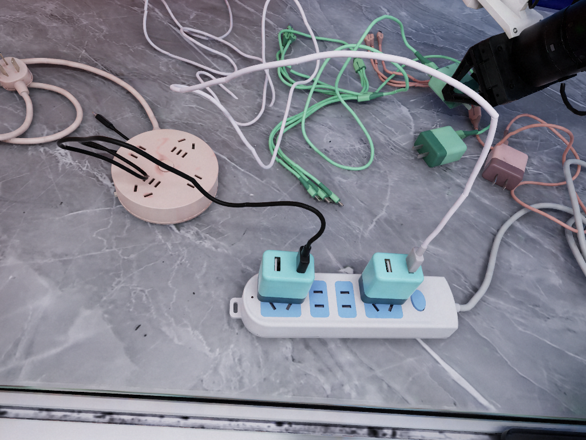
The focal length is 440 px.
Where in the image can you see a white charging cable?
(180,89)

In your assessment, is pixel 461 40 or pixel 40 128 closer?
pixel 40 128

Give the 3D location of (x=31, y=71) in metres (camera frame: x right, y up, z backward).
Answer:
(-0.301, 0.171, -0.503)

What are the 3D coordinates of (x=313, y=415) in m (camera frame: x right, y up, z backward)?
(0.017, -0.157, -0.352)

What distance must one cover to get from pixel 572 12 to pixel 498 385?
1.087 feet

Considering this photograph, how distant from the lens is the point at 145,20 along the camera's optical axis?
1.759 feet

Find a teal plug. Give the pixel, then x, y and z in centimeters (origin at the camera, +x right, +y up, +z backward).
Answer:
(375,288), at (6.7, -5.5, -35.1)

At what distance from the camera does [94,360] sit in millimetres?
345

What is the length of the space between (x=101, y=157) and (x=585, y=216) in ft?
1.73

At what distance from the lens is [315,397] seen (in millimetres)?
358

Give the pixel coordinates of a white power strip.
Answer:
[327,301]

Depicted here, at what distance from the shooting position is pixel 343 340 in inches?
15.26

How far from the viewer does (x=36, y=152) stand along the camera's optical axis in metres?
0.44

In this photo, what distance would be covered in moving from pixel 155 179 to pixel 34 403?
20.5 centimetres

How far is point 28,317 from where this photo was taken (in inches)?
13.95

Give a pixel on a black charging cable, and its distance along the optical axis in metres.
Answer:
(128,146), 0.262 metres

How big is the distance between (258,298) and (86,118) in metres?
0.29

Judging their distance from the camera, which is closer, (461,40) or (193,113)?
(193,113)

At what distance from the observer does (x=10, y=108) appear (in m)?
0.47

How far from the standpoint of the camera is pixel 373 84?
59.4 cm

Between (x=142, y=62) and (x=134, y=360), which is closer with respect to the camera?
(x=134, y=360)
